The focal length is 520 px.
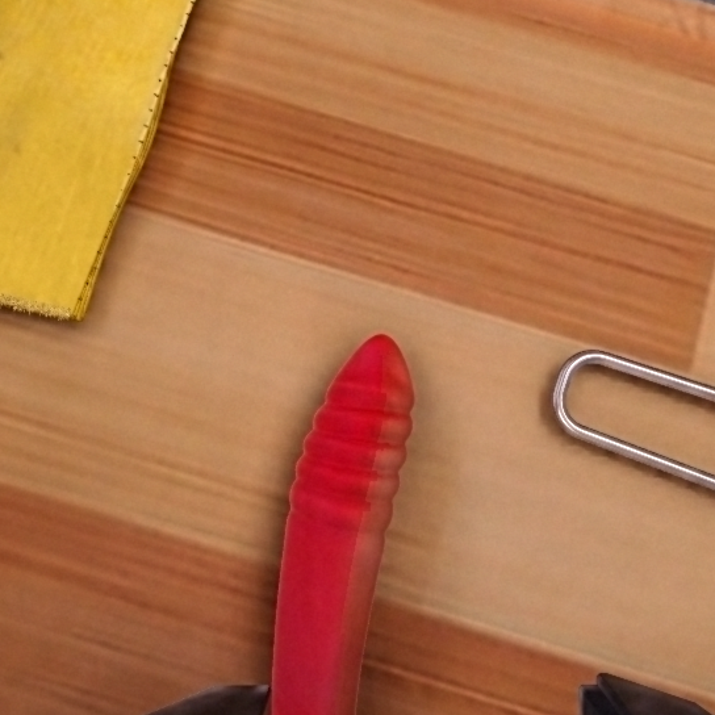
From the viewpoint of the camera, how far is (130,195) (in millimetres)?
109

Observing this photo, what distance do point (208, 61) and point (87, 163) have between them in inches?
1.32

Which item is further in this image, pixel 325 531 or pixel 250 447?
pixel 250 447

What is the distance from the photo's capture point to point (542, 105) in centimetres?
10.7

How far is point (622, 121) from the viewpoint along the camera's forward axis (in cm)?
10.6

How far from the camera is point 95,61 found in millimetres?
105

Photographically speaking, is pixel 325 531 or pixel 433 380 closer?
pixel 325 531

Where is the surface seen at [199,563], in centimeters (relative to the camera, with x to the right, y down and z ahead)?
(-3.0, 3.9, 10.4)

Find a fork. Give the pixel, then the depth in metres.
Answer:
[316, 706], 0.080 metres

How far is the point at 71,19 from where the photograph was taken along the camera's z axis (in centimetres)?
10.6

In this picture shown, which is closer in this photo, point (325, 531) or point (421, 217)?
point (325, 531)

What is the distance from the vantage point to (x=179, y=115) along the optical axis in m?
0.11

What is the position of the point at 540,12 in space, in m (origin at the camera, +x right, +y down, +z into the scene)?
(0.040, -0.075, 0.108)

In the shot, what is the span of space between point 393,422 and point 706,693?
0.272 feet

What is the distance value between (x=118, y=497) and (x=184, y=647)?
31 millimetres

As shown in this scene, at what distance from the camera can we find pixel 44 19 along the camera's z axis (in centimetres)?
10.6

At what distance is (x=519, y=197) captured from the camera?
10.6 cm

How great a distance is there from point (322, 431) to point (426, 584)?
3.8 centimetres
